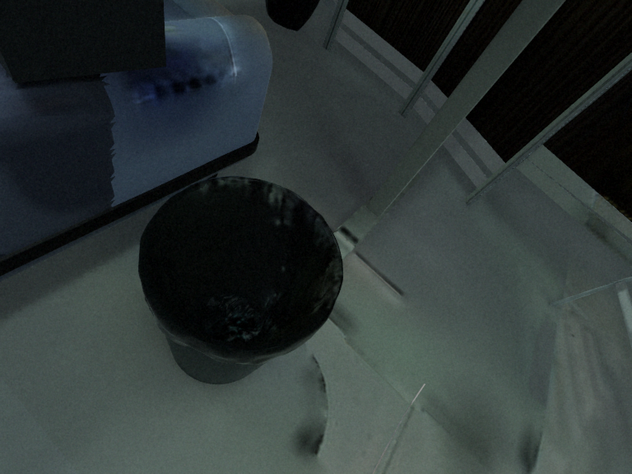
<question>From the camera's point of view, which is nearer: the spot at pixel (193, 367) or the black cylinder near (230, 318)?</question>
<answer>The spot at pixel (193, 367).</answer>
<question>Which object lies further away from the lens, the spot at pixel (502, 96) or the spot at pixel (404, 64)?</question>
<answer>The spot at pixel (404, 64).</answer>
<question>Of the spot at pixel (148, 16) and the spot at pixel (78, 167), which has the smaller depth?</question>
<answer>The spot at pixel (148, 16).</answer>
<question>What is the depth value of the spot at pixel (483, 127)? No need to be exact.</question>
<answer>Around 1.07 m.</answer>
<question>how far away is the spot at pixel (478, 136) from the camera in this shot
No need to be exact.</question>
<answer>Around 1.08 m.</answer>
